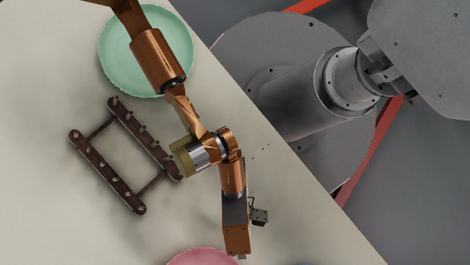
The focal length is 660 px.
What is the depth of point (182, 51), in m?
1.356
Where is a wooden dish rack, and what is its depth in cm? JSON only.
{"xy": [158, 154], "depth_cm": 130.5}
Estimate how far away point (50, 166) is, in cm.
127.4
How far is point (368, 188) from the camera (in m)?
2.235
